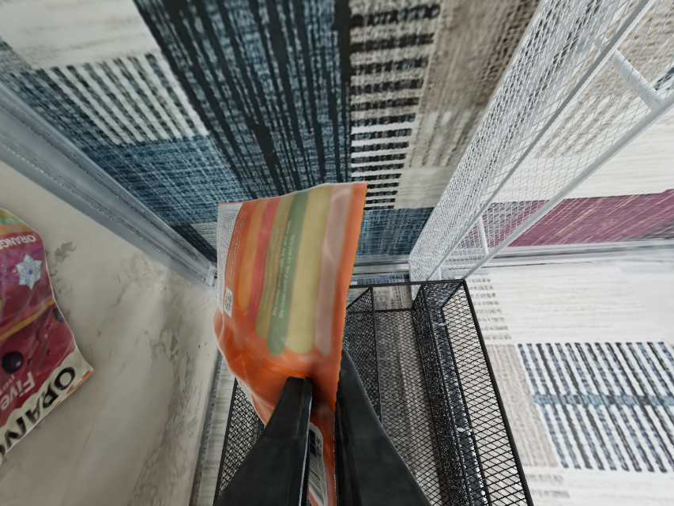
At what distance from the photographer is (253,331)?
3.48 inches

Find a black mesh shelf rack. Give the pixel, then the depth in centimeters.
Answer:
(523,483), 21.5 centimeters

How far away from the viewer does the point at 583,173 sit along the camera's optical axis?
163 mm

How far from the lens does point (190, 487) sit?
303mm

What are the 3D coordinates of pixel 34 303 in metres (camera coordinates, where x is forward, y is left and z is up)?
(0.136, 0.193, -0.032)

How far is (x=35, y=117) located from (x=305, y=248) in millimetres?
317

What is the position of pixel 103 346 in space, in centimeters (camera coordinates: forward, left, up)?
(20.2, 21.7, -8.6)

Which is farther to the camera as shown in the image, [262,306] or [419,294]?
[419,294]

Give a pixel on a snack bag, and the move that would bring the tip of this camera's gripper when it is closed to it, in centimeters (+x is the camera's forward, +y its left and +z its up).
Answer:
(256,314), offset (-0.7, 2.5, 2.2)

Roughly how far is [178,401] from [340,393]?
13.29 inches

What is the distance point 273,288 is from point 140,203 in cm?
33.9

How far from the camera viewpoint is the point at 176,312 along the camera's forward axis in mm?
296

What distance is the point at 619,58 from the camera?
14.6 cm

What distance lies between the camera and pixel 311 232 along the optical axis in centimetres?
7.3

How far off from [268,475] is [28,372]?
192 millimetres

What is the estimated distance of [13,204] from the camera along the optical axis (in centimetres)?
14.7

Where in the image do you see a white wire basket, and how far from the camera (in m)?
(653, 118), 0.129 m

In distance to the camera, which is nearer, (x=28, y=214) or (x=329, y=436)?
(x=329, y=436)

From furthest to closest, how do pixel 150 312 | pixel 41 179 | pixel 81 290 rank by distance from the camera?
1. pixel 150 312
2. pixel 81 290
3. pixel 41 179

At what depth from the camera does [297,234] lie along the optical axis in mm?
76
